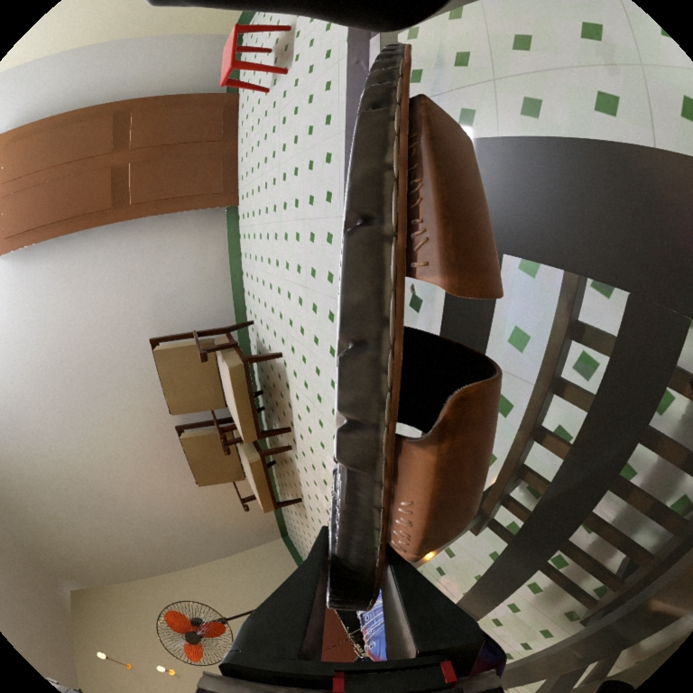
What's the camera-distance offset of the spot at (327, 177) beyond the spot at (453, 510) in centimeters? 92.1
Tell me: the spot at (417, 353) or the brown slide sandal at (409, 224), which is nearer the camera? brown slide sandal at (409, 224)
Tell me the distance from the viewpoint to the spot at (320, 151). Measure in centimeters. 99.0
